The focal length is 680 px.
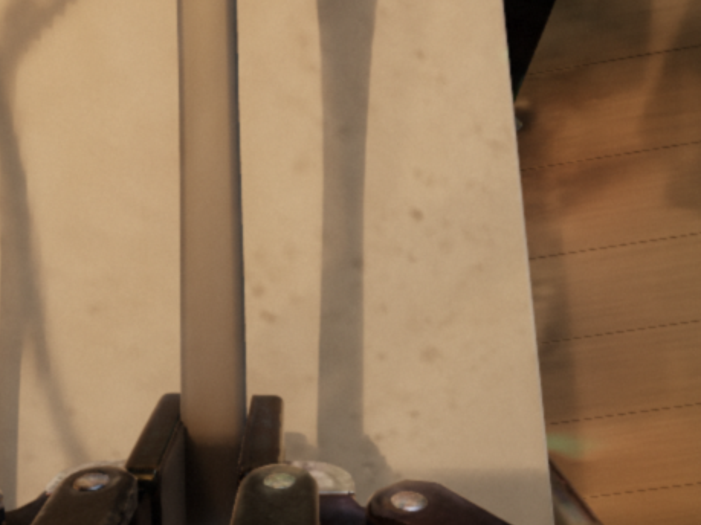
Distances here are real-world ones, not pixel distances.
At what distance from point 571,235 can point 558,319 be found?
138 millimetres

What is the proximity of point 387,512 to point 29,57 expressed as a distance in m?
0.165

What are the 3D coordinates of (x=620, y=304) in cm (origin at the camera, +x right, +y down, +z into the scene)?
(43.6, 6.9, 114.0)

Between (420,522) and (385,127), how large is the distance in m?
0.129

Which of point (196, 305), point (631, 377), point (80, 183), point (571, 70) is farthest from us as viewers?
point (631, 377)

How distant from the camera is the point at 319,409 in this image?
208mm

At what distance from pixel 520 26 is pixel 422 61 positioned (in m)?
0.804

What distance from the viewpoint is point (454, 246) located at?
20.2cm

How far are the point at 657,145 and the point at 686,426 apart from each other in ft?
1.538

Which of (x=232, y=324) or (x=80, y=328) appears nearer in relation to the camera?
(x=232, y=324)

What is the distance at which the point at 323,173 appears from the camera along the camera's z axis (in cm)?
19.7

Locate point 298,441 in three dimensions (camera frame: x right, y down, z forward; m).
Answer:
(-0.016, 0.056, 0.209)

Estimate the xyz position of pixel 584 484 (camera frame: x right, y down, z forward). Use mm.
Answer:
(398, 381, 1184)

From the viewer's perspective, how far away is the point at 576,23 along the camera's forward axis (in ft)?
3.524

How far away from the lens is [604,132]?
1.099 m

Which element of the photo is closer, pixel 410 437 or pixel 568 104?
pixel 410 437

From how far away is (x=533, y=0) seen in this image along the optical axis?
3.029 ft

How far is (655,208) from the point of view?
3.674 feet

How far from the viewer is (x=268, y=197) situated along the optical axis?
0.649ft

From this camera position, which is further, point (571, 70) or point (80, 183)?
point (571, 70)

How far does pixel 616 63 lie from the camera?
42.72 inches

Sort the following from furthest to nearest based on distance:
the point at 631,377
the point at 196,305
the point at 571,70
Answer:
1. the point at 631,377
2. the point at 571,70
3. the point at 196,305

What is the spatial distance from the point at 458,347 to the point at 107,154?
11.8 cm
